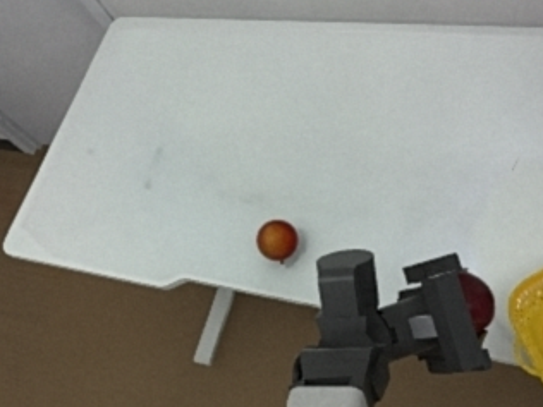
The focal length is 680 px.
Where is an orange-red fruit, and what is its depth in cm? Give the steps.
Pixel: (279, 232)
Endpoints: (257, 230), (297, 250)
Apparent span = sqrt((297 - 257)^2 + (250 - 230)^2) = 45 px
Physical span: about 7.3 cm
Distance = focal length * physical span / apparent span = 680 * 7.3 / 45 = 110.3 cm
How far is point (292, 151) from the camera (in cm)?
126.1
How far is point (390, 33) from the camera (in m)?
1.30
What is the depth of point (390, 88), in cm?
125.2
